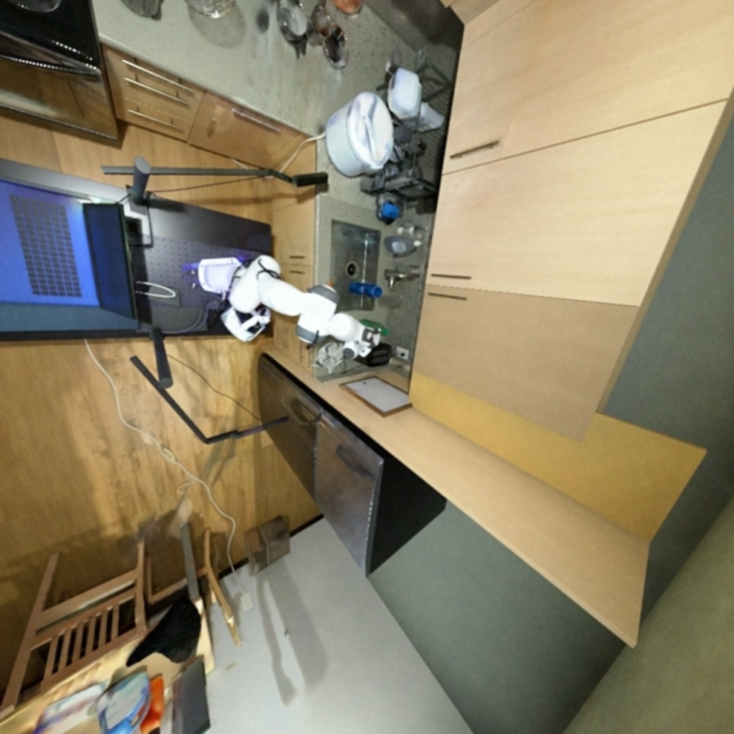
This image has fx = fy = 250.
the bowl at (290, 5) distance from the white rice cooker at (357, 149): 0.558 m
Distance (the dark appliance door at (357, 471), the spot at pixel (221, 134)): 1.891 m
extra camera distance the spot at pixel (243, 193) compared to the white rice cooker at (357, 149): 0.698 m
